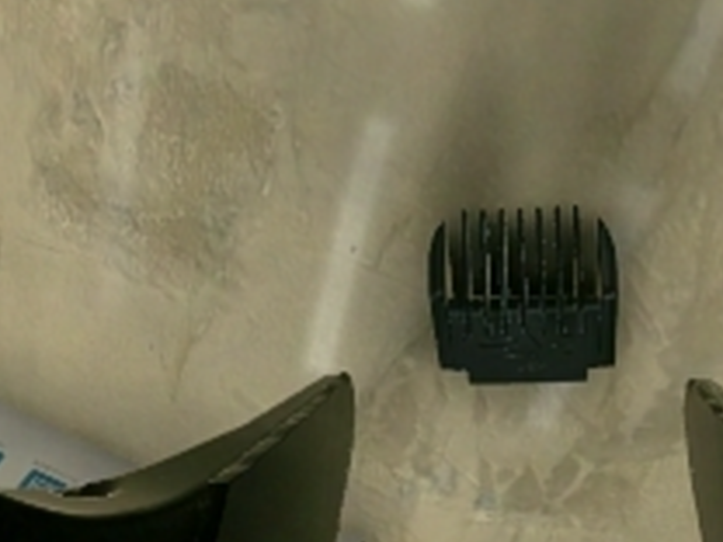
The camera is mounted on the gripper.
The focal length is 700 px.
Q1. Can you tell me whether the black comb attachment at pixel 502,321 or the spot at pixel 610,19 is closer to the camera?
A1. the spot at pixel 610,19

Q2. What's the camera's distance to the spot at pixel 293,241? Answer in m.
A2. around 0.198 meters

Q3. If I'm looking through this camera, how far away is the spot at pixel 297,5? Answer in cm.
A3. around 16.7 centimeters

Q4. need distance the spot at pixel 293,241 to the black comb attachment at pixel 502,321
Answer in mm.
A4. around 63 millimeters

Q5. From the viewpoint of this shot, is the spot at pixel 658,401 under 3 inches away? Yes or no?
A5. no

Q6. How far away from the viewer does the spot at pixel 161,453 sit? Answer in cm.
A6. around 25.5 centimeters

